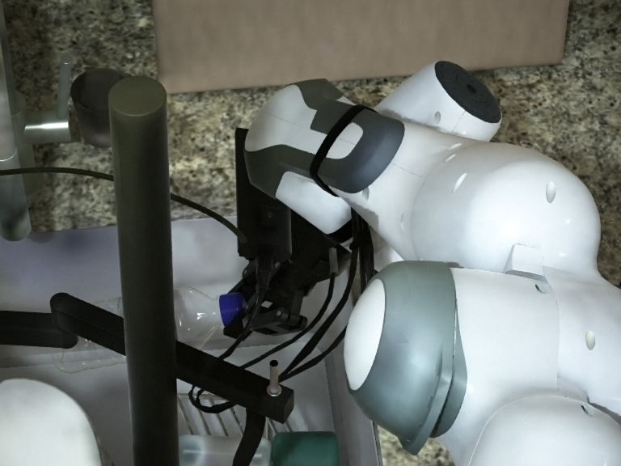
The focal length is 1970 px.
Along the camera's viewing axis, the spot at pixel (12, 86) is 174.9 centimetres out.
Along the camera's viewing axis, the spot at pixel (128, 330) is 114.1 centimetres out.
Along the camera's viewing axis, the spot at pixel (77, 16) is 189.8 centimetres out.
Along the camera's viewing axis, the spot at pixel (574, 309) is 116.1 centimetres out.
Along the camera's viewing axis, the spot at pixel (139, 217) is 105.5 centimetres out.
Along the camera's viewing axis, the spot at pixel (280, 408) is 130.0 centimetres out.
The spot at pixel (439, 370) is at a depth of 111.5 centimetres.
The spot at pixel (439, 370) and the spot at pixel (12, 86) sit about 74.7 centimetres from each other.
